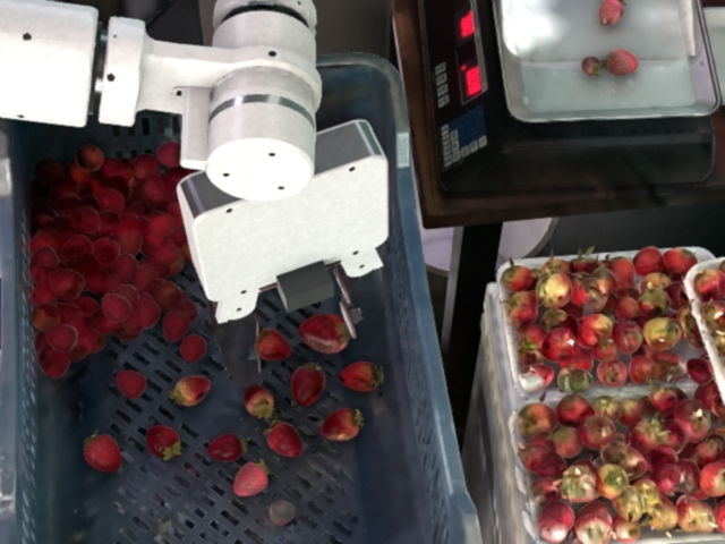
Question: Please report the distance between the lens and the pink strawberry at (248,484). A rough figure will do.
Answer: 1.4 meters

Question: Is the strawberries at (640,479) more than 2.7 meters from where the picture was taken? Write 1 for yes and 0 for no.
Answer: 0

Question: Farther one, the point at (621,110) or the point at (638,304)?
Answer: The point at (621,110)

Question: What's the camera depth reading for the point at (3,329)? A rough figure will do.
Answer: 1.3 meters

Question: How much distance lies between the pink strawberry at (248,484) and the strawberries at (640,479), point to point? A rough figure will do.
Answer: 0.4 meters

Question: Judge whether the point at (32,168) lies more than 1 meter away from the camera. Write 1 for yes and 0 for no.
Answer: 1

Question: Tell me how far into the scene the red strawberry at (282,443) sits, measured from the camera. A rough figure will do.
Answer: 1.4 meters

